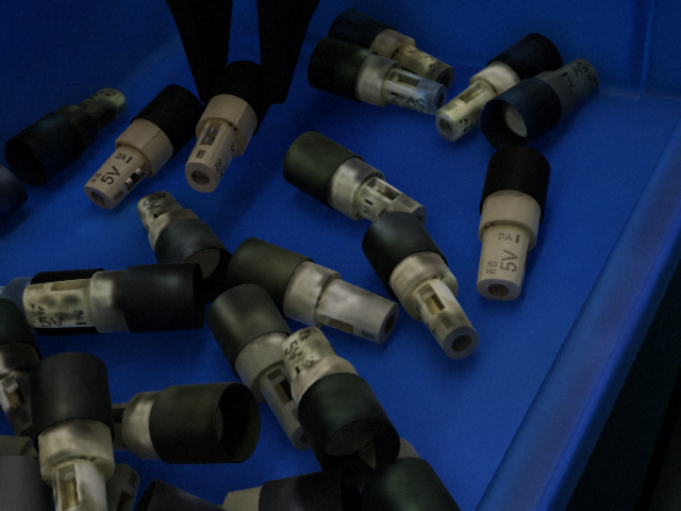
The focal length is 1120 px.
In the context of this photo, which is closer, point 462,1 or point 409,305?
point 409,305

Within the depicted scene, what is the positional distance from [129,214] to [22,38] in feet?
0.284

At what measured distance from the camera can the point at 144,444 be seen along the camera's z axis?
312 mm

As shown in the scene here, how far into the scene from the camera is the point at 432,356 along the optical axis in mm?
355

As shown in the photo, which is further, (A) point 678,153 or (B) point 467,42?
(B) point 467,42

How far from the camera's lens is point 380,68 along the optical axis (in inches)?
17.85

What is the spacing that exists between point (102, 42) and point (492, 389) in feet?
0.813

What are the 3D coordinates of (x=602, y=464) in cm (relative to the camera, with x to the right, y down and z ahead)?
(7.5, 6.0, 32.1)

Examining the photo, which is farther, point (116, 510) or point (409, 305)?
point (409, 305)

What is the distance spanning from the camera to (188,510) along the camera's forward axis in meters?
0.274

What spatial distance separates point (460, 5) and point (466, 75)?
29 millimetres

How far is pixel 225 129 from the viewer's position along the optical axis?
1.323 feet

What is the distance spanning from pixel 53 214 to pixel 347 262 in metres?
0.124

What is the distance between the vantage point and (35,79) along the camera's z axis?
0.458m

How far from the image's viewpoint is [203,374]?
363mm

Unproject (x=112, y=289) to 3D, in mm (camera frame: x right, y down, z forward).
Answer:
(-72, 11, 356)

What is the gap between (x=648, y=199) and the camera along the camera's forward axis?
0.939 feet
